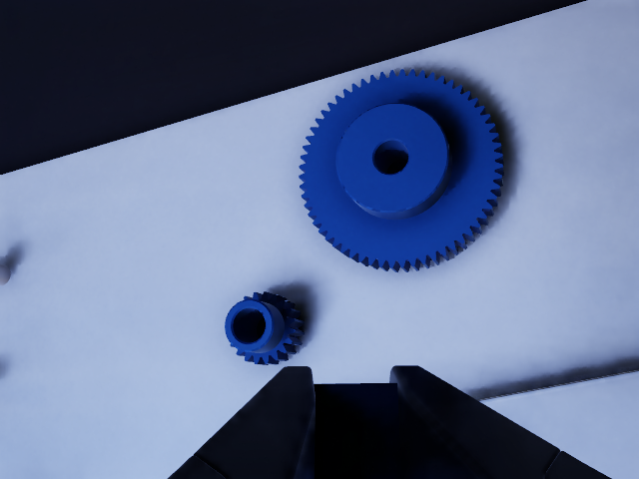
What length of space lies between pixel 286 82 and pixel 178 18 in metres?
0.05

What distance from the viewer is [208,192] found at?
25.4 centimetres

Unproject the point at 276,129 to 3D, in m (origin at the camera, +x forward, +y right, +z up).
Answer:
(0.251, -0.015, 0.037)

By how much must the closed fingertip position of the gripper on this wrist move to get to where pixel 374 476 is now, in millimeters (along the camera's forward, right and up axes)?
(-13, 4, -7)

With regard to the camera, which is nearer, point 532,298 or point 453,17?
point 532,298

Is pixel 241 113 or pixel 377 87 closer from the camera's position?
pixel 377 87

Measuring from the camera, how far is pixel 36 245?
0.27 meters

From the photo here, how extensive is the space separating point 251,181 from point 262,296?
0.139 feet

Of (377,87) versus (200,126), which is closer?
(377,87)

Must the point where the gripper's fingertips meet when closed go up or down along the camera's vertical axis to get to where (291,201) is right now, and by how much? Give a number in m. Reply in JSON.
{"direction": "up", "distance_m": 0.037}

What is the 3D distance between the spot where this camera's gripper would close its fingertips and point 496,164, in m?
0.13

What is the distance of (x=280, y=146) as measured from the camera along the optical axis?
0.25 metres

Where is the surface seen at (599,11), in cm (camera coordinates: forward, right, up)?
(22.9, 8.6, 7.0)

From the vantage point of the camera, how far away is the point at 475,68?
0.24m

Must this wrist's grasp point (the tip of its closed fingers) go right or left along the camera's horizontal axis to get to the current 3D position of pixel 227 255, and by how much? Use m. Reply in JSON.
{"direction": "left", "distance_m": 0.034}

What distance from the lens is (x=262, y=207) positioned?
24.8cm

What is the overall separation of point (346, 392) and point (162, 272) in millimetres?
162

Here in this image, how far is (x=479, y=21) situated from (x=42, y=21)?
16.9 centimetres

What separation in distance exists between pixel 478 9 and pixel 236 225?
0.11m

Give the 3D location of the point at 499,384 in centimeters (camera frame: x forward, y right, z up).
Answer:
(21.7, 5.2, -4.2)

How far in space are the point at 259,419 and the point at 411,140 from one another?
145 mm

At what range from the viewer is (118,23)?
0.28 meters

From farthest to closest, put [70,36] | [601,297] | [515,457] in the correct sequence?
[70,36], [601,297], [515,457]

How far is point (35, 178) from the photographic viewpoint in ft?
0.90

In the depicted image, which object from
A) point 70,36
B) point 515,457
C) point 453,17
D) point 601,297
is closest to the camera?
point 515,457

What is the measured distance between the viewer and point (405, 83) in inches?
9.12

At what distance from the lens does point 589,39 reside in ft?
0.75
